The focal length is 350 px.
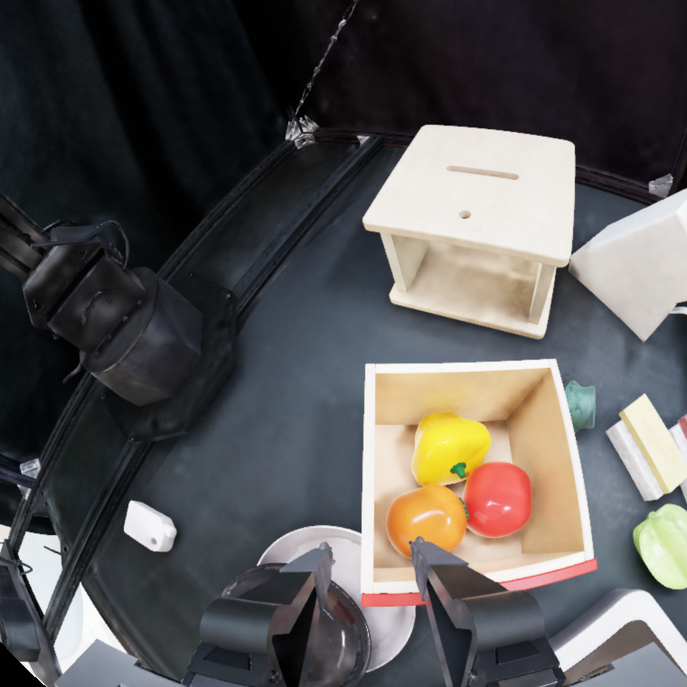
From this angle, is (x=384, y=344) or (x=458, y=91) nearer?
(x=384, y=344)

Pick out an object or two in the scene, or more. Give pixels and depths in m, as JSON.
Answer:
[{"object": "knife block", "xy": [663, 248], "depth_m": 0.161}, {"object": "yellow toy pepper", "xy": [453, 452], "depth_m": 0.192}, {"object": "small white block", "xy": [146, 531], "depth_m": 0.275}]

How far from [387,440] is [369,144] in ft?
1.393

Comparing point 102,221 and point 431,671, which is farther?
point 102,221

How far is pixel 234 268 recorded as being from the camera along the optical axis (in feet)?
1.417

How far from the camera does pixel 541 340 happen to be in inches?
10.51

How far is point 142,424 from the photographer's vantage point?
0.324 metres

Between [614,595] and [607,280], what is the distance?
0.256m

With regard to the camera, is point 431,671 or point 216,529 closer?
point 431,671

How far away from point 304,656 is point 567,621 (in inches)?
8.18

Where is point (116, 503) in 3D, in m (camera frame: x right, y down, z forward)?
(-0.261, 0.188, 0.315)

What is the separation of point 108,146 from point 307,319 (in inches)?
13.89

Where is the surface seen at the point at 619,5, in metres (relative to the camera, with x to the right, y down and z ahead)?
(0.250, -0.308, 0.133)

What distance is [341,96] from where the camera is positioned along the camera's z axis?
1.463ft

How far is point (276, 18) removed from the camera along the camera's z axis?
1.160ft

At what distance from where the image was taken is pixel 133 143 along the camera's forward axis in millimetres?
350

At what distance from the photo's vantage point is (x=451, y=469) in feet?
0.652

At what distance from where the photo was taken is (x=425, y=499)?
18.3 cm
